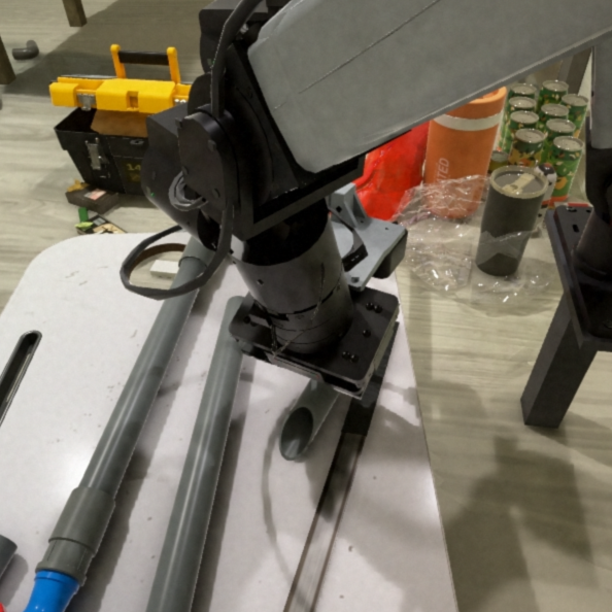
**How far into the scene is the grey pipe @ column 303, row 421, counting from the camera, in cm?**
Around 44.3 centimetres.

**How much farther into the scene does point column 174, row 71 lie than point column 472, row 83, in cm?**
Around 87.7 centimetres.

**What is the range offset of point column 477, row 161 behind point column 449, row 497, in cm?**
Around 32.5 centimetres.

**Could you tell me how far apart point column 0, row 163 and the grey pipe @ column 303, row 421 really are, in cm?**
Around 117.8 centimetres.

